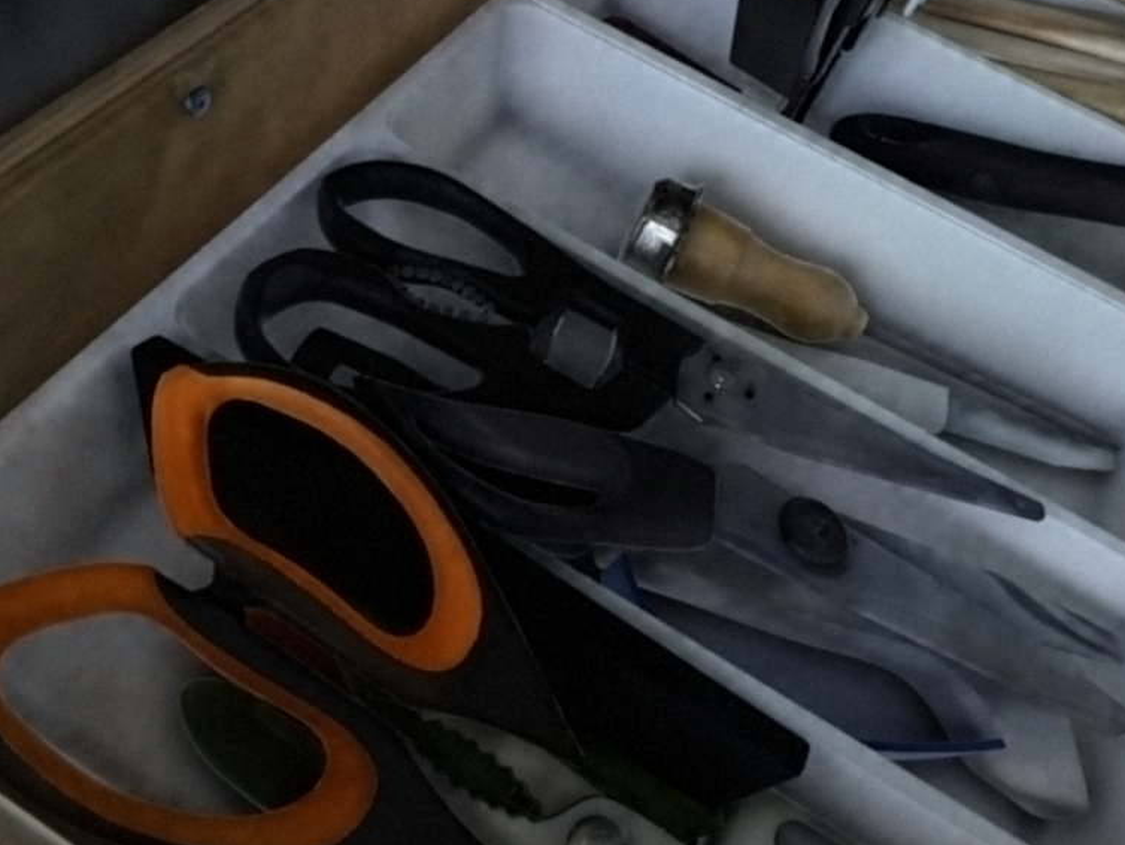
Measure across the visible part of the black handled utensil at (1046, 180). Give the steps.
Physical size ≈ 2.4 cm
Endpoints: (1040, 213), (1053, 152)
Size in the image = √((1053 − 1040)² + (213 − 152)²) = 62 px
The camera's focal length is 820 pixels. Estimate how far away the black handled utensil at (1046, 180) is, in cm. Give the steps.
Depth = focal length × physical size / size in the image = 820 × 2.4 / 62 = 31.7 cm
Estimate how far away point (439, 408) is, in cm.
18.2
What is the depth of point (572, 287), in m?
0.223
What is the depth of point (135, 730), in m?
0.198
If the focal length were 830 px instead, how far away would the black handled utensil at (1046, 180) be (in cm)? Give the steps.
Depth = focal length × physical size / size in the image = 830 × 2.4 / 62 = 32.1 cm
